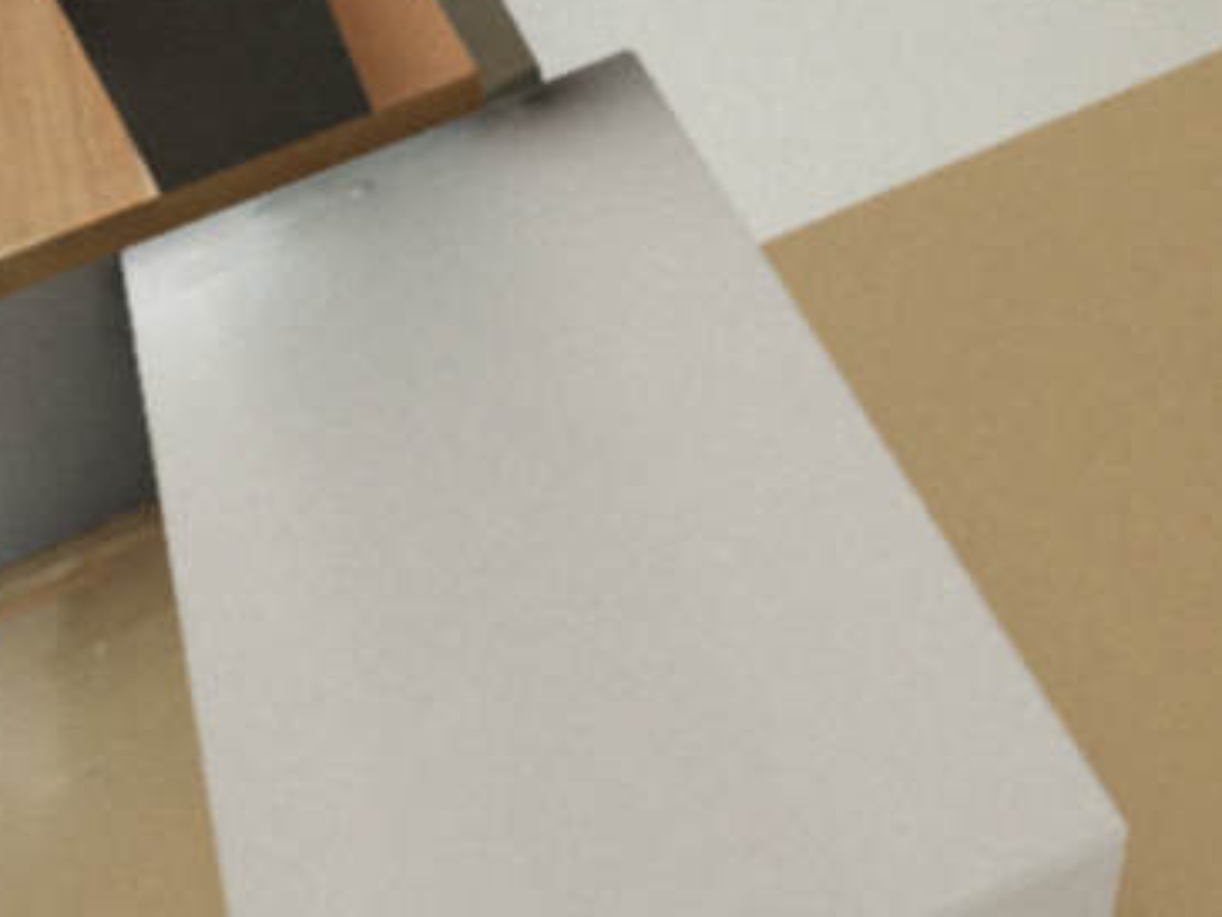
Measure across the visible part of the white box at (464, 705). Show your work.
Real span ≈ 16.0 cm
Endpoints: (211, 807), (933, 518)
Span in the image = √((933 − 211)² + (807 − 518)²) = 778 px
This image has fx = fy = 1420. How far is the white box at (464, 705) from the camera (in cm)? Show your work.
Depth = focal length × real span / span in the image = 1420 × 16.0 / 778 = 29.2 cm
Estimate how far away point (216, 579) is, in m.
0.324
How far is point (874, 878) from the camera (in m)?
0.257
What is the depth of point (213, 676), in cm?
30.7
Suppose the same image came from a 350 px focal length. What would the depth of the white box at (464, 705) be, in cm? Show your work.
Depth = focal length × real span / span in the image = 350 × 16.0 / 778 = 7.2 cm
